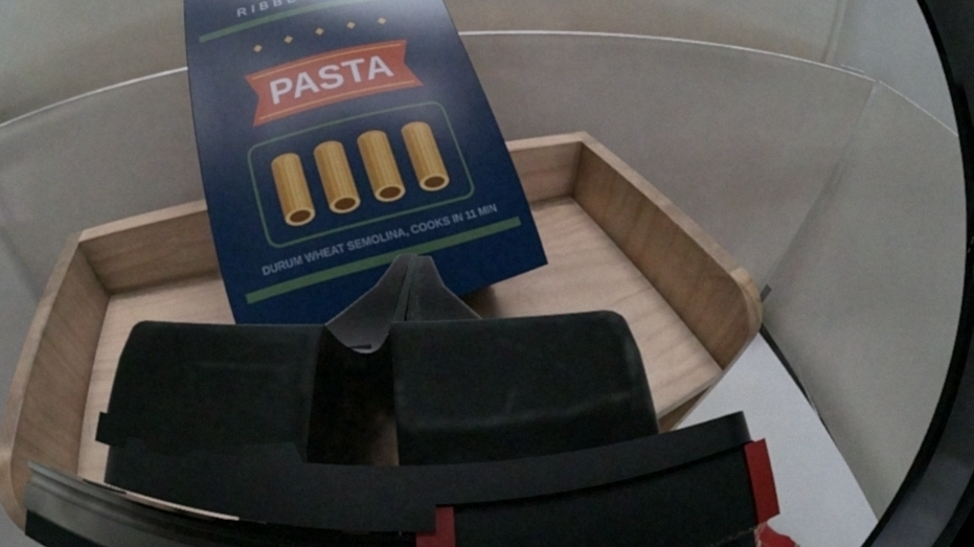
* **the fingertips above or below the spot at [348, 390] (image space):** above
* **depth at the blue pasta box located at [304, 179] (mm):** 175
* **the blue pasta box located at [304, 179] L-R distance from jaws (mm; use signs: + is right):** -46
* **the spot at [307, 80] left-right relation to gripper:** left
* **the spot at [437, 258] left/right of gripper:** right
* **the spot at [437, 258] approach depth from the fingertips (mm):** 19
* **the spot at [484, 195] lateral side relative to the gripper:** right
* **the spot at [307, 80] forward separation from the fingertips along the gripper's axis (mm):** 87
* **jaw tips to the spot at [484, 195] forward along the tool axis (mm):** 47
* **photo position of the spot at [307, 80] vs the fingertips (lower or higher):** higher
